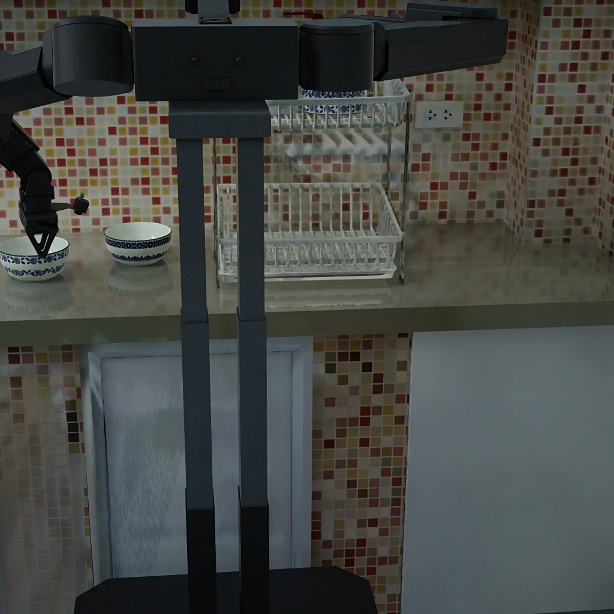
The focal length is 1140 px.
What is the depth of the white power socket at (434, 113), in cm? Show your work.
Real span ≈ 12.0 cm
Edges: (415, 114), (462, 113)
Span in the image = sqrt((462 - 415)^2 + (114 - 113)^2) = 47 px
Distance from the camera = focal length * real span / span in the image = 1140 * 12.0 / 47 = 291.1 cm
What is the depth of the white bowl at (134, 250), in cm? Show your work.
Real span ≈ 14.5 cm
Edges: (105, 243), (170, 243)
Span in the image = 170 - 105 = 65 px
Distance from the camera = focal length * real span / span in the image = 1140 * 14.5 / 65 = 254.3 cm
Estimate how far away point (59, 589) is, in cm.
250.2
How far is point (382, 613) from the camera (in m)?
2.619
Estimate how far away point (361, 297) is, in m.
2.396
